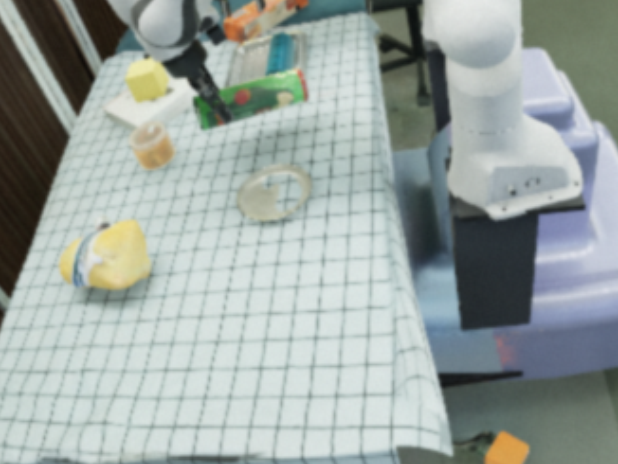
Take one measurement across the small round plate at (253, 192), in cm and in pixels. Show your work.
Physical size: about 13.7 cm
Opposite edges: (237, 204), (311, 179)
Size in the image = sqrt((311 - 237)^2 + (204 - 179)^2) = 78 px
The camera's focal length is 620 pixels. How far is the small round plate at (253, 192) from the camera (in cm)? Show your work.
Distance from the camera = focal length * physical size / size in the image = 620 * 13.7 / 78 = 108.9 cm
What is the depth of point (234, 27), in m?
1.45
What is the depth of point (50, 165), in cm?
143.1
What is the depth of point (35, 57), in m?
1.32
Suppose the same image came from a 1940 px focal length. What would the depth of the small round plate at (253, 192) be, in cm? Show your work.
Distance from the camera = focal length * physical size / size in the image = 1940 * 13.7 / 78 = 340.7 cm
